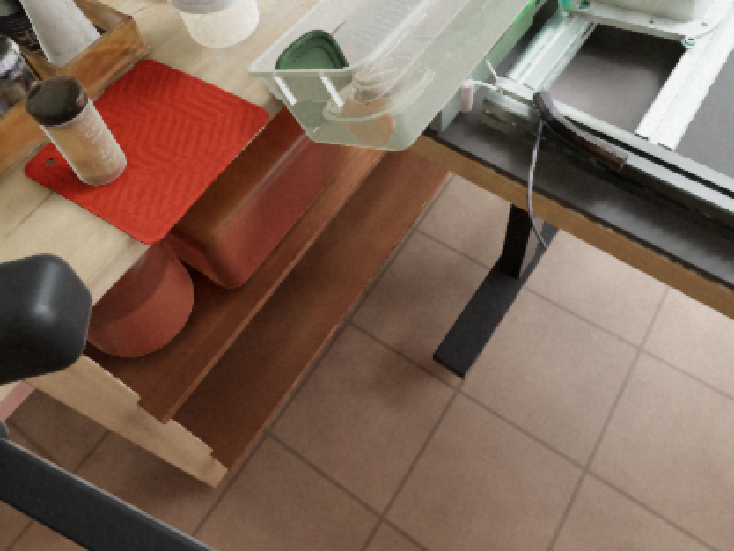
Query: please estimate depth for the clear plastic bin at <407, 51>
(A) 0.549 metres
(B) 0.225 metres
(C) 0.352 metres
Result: (A) 0.549 metres
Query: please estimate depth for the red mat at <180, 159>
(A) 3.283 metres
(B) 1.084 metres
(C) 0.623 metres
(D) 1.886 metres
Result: (C) 0.623 metres
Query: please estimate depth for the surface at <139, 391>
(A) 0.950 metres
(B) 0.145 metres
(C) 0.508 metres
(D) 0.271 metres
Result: (A) 0.950 metres
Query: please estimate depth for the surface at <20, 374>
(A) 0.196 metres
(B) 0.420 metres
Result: (A) 0.196 metres
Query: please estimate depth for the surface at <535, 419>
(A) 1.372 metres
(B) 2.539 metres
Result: (A) 1.372 metres
